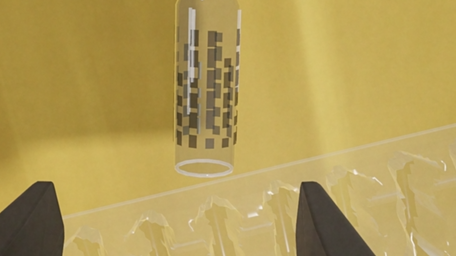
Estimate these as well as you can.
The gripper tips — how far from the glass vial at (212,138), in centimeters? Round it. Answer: 5 cm
